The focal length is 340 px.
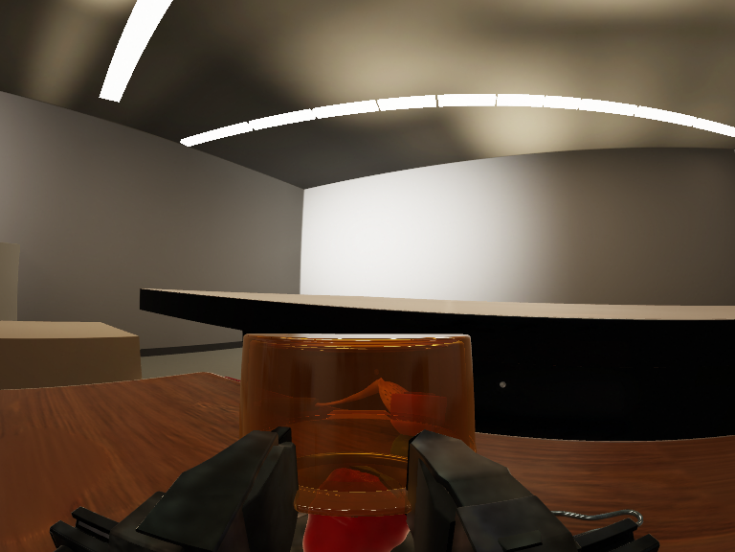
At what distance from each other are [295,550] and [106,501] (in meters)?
0.102

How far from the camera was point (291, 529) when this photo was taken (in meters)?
0.060

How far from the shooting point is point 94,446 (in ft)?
0.530

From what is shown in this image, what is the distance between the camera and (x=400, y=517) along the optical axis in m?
0.099

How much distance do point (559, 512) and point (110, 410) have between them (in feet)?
1.092

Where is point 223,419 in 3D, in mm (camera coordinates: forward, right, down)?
(261, -125, 124)

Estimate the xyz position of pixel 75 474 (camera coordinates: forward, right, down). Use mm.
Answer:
(122, -169, 115)

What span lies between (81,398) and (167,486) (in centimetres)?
19.6

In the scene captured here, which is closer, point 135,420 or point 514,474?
point 514,474

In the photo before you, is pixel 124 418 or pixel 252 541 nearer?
pixel 252 541

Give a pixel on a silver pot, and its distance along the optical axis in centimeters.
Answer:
[622, 512], 8.1 centimeters

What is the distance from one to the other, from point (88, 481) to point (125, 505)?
3.6 centimetres

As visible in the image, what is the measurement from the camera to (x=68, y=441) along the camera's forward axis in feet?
0.508

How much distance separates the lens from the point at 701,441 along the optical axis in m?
0.145

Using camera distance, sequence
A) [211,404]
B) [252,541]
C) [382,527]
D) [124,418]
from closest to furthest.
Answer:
1. [252,541]
2. [382,527]
3. [124,418]
4. [211,404]

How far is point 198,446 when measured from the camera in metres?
0.201

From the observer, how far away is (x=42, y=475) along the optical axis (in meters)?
0.107

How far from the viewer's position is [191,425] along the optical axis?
237 mm
